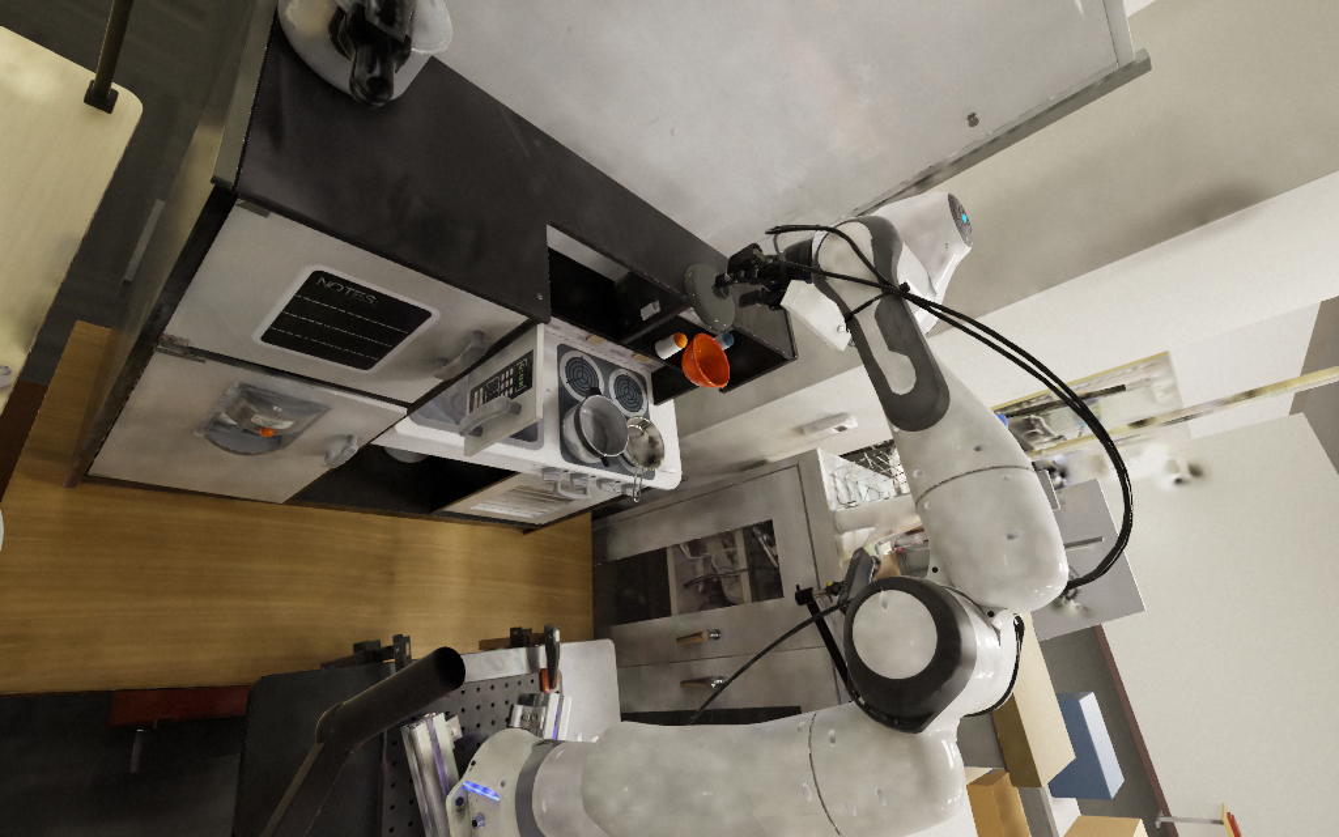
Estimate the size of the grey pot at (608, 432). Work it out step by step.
Physical size ≈ 12.9 cm
Edge pixels: (572, 406), (619, 453)
Size in the image = √((619 − 572)² + (453 − 406)²) = 66 px
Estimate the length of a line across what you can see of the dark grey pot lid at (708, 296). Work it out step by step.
Physical size ≈ 11.5 cm
Edge pixels: (685, 268), (731, 324)
Size in the image = √((731 − 685)² + (324 − 268)²) = 72 px
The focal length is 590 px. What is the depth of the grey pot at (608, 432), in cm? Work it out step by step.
Depth = focal length × physical size ÷ size in the image = 590 × 12.9 ÷ 66 = 115.3 cm
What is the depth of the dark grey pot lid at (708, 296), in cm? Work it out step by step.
Depth = focal length × physical size ÷ size in the image = 590 × 11.5 ÷ 72 = 94.2 cm
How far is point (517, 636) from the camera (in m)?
1.07
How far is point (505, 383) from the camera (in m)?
0.69
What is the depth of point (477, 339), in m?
0.67
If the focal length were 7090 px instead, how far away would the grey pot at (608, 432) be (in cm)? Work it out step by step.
Depth = focal length × physical size ÷ size in the image = 7090 × 12.9 ÷ 66 = 1385.8 cm
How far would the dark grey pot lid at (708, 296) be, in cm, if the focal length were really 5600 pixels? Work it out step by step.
Depth = focal length × physical size ÷ size in the image = 5600 × 11.5 ÷ 72 = 894.4 cm
